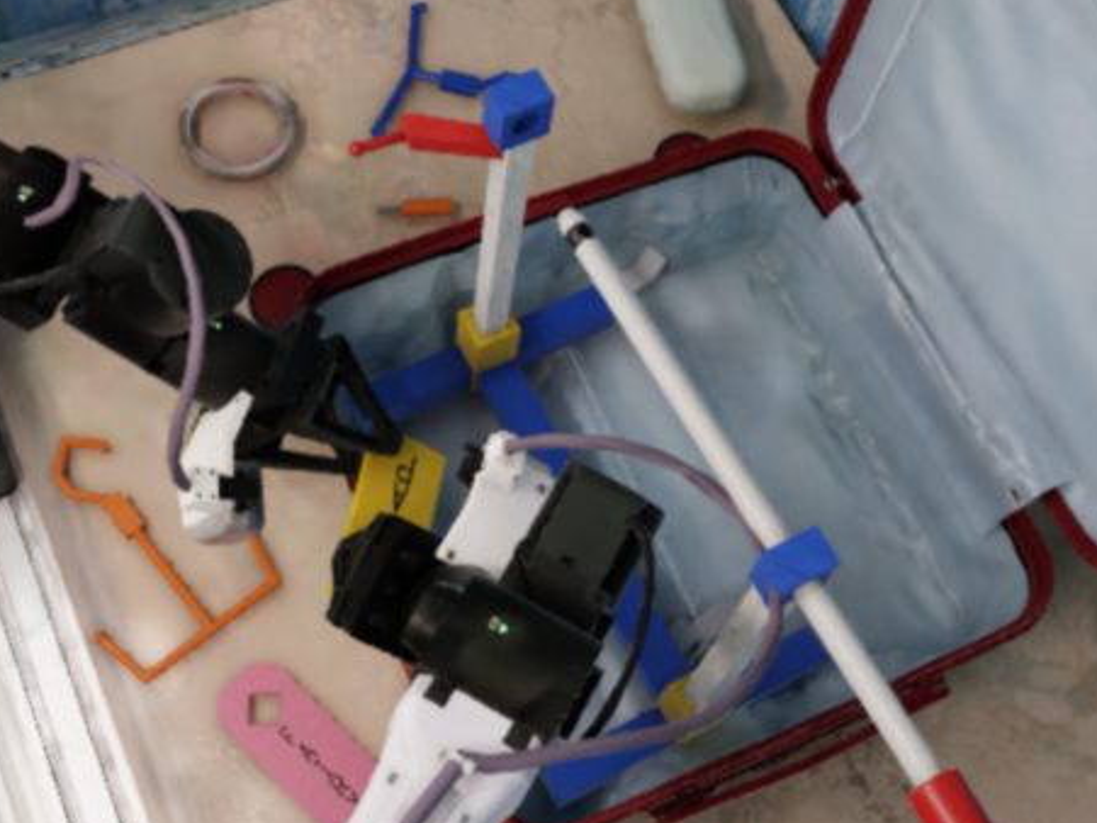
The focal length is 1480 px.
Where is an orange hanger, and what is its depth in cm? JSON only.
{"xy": [127, 527], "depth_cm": 105.5}
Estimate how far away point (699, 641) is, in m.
1.061
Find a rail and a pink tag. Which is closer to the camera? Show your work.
Rail: at (947, 794), depth: about 66.0 cm
Pink tag: at (285, 748), depth: about 100.4 cm
Compare the depths: 66.0 < 100.4
Closer: rail
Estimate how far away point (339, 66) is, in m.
1.253
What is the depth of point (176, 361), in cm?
83.4
